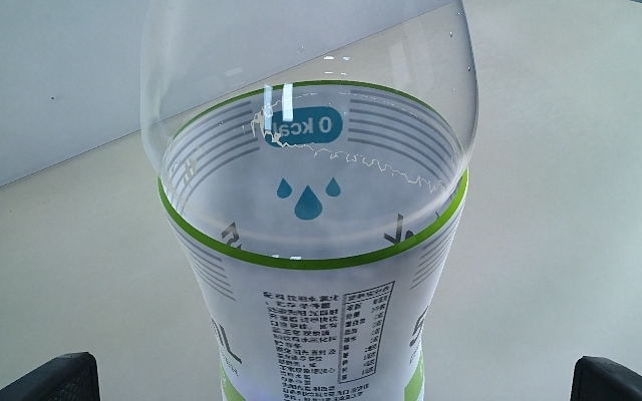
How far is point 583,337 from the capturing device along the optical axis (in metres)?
0.27

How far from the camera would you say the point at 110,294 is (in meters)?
0.29

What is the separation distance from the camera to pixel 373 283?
11.4 centimetres

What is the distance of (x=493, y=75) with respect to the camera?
474 millimetres

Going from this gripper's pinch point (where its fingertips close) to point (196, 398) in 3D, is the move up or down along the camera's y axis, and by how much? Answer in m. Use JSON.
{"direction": "down", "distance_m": 0.041}

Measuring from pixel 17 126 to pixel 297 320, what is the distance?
0.30m

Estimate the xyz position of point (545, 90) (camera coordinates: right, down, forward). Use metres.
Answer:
(0.173, -0.085, 0.452)

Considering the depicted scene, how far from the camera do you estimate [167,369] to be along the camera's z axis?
0.26m

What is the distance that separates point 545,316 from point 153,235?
20.7cm

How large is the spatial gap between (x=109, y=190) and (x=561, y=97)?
12.96 inches

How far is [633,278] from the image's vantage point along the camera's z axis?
0.29 meters

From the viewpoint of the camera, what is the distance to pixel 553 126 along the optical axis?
1.347 ft

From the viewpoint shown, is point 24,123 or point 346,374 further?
point 24,123

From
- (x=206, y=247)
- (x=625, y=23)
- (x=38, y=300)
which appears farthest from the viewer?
(x=625, y=23)

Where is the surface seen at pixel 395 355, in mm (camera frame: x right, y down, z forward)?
(18, 38, 143)

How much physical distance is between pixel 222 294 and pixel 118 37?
298mm

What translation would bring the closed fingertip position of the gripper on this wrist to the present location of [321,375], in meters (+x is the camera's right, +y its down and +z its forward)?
(-0.002, 0.000, 0.015)

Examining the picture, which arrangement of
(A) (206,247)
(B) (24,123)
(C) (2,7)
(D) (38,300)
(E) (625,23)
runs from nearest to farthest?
(A) (206,247) → (D) (38,300) → (C) (2,7) → (B) (24,123) → (E) (625,23)

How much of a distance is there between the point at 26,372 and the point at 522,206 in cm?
26.9

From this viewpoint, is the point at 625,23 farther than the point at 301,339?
Yes

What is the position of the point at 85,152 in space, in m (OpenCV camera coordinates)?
(-0.157, -0.032, 0.392)

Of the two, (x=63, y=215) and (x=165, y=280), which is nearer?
(x=165, y=280)

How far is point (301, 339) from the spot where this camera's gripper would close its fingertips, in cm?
1.4

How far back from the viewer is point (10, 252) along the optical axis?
31.6 centimetres

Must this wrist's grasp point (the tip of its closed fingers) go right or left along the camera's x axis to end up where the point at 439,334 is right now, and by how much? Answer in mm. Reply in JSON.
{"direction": "right", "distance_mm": 52}

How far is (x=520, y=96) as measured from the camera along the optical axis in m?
0.45

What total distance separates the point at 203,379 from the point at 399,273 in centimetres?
16.3
